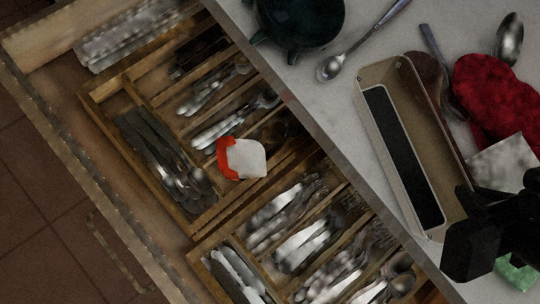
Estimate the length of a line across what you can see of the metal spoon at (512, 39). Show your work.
Actual size ≈ 4.5 cm
Edges: (495, 34), (522, 43)
Size in the image = √((522 - 495)² + (43 - 34)²) = 28 px
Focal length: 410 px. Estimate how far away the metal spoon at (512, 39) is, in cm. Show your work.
Distance from the camera = focal length × actual size / size in the image = 410 × 4.5 / 28 = 65.9 cm
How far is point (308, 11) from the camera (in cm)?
56.7
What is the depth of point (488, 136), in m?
0.593
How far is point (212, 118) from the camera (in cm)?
74.1
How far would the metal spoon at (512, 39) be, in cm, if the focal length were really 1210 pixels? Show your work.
Distance from the camera = focal length × actual size / size in the image = 1210 × 4.5 / 28 = 194.5 cm
